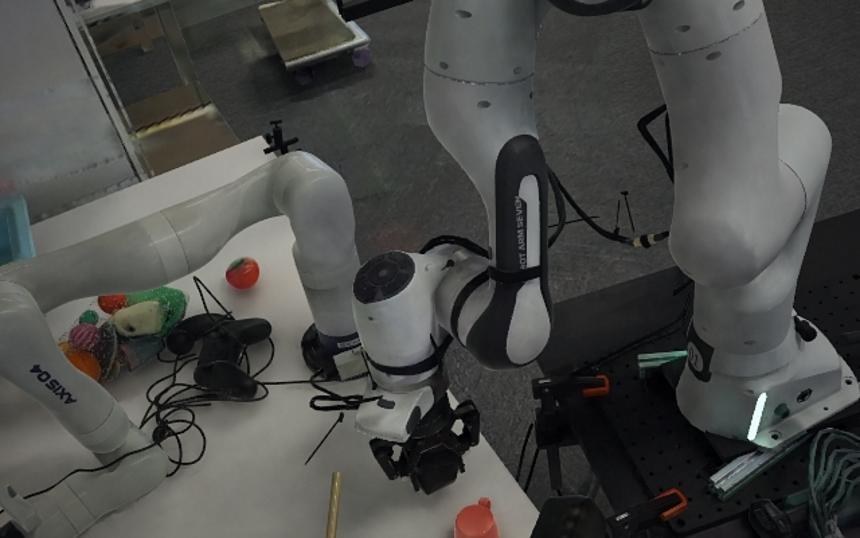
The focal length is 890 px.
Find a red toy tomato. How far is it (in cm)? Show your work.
Position in the image: (249, 275)
Opposite edges: (225, 273), (259, 273)
Apparent size = 259 − 225 = 34 px
Actual size ≈ 5.8 cm
Distance from the camera = focal length × actual size ÷ apparent size = 890 × 5.8 ÷ 34 = 151.8 cm
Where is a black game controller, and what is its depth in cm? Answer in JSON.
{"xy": [212, 351], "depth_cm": 140.5}
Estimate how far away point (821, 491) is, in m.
1.05
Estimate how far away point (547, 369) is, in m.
1.30
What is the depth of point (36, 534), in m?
1.17
